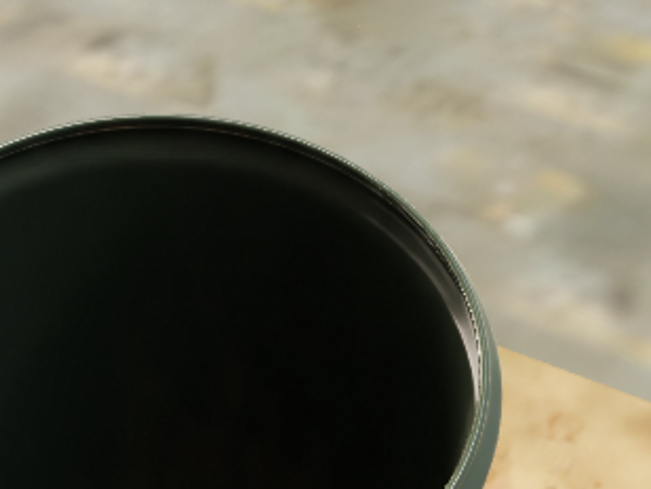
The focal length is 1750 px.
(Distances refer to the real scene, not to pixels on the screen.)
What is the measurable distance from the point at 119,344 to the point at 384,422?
46 mm

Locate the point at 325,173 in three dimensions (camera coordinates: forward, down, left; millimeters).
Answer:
(251, -10, 0)

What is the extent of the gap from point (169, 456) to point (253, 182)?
75 mm

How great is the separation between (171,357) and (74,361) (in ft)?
0.053

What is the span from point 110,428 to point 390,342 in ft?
0.217

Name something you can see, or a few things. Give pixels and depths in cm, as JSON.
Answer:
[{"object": "cylinder", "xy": [129, 433], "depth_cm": 30.6}]

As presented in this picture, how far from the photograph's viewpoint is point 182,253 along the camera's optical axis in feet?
0.888

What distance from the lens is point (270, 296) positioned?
274 mm

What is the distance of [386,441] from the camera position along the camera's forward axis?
27.6 centimetres

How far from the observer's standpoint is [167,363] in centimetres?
29.2

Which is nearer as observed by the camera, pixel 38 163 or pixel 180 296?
pixel 38 163

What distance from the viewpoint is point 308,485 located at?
0.305 m

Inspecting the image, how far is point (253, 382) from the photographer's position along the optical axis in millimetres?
292

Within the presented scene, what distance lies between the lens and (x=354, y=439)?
285mm

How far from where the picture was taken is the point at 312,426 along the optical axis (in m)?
0.292

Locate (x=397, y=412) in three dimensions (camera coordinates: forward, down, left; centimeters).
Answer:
(26.8, 2.5, -1.1)
